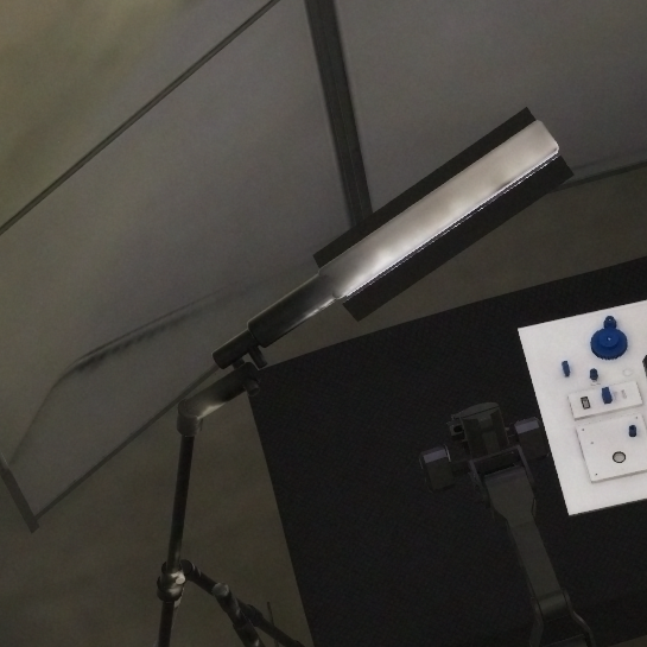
Question: Please tell me the depth of the light stand at x=413, y=209 as seen from the camera.
A: 6.51 meters
B: 2.89 meters
C: 4.33 meters
D: 1.92 meters
Answer: B

Question: What's the as-the-crow-flies distance from the light stand at x=413, y=209 to the large blue gear at x=598, y=346?
A: 0.37 meters
B: 0.82 meters
Answer: B

Question: Which is the closer of the two, the point at x=160, y=538 or the large blue gear at x=598, y=346?
A: the large blue gear at x=598, y=346
B: the point at x=160, y=538
Answer: A

Question: What is the direct line distance between the point at x=160, y=538 and the point at x=141, y=632?
A: 0.10 meters
B: 0.47 meters
C: 0.22 meters
D: 0.05 meters
Answer: C

Question: Distance from camera: which is greater, the point at x=318, y=576 or the point at x=566, y=257?
A: the point at x=318, y=576
B: the point at x=566, y=257
Answer: B

Question: What distance separates the point at x=329, y=645 from the camera?
A: 3.36 meters
B: 6.57 meters
C: 1.72 meters
D: 12.84 meters
Answer: A

Question: Compare the point at x=141, y=632 with the point at x=512, y=414: which one is closer to the camera?
A: the point at x=512, y=414
B: the point at x=141, y=632
Answer: A

